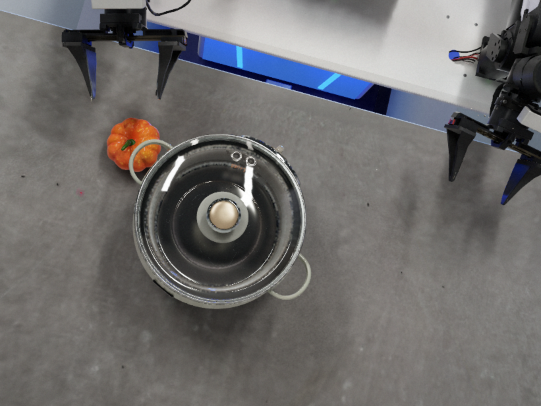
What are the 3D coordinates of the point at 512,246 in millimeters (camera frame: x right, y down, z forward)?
(397, 72, 1261)

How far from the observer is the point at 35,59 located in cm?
120.0

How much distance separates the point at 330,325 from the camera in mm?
1206

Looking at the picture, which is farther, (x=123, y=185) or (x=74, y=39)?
(x=123, y=185)

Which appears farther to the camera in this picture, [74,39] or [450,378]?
[450,378]

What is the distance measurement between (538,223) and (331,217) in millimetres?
348

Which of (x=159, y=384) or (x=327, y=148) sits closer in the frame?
(x=159, y=384)

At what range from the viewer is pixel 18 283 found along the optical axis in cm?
115.4

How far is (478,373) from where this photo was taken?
122.6 centimetres

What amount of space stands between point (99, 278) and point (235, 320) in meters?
0.22

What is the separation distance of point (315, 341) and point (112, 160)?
0.42m

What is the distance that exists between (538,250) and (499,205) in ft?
0.32

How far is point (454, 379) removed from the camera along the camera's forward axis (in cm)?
122.0

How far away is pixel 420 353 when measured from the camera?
1.22 metres

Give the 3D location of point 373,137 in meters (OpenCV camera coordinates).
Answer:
(0.168, -0.107, 1.254)

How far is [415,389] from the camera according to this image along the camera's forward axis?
121.0cm

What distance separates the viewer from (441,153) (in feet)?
4.15
